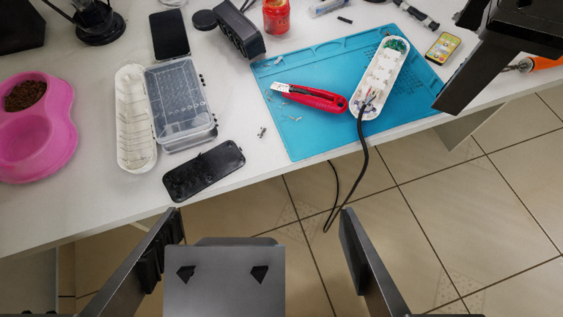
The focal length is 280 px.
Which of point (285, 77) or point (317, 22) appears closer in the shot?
point (285, 77)

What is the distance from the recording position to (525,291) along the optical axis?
3.472 feet

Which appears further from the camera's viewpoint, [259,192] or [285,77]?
[259,192]

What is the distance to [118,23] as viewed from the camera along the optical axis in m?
0.599

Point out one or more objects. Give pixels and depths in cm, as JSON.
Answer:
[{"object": "yellow rectangular slab", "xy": [436, 50], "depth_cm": 55.7}, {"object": "pink double bowl", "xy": [31, 141], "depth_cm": 47.9}, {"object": "black power cable", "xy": [361, 111], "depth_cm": 46.7}, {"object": "black smartphone", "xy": [164, 39], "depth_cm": 57.9}, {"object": "red utility knife", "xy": [306, 95], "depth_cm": 49.2}, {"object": "clear lidded case", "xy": [181, 111], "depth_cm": 44.2}]

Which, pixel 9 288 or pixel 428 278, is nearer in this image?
pixel 9 288

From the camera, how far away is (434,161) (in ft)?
4.275

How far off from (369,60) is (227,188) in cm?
37.0

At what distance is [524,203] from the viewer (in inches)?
47.55

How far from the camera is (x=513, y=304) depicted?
1.041 meters

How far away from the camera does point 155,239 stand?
139 mm

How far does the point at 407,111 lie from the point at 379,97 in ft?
0.180

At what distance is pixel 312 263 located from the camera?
1.113m

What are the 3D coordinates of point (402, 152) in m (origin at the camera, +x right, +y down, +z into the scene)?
(0.573, -0.029, 1.325)

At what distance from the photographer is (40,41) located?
22.85 inches

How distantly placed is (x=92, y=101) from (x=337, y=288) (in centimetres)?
99.3

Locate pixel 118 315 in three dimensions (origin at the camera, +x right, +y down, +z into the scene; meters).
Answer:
(-0.064, 0.061, 0.109)

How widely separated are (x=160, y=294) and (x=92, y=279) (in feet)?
0.931
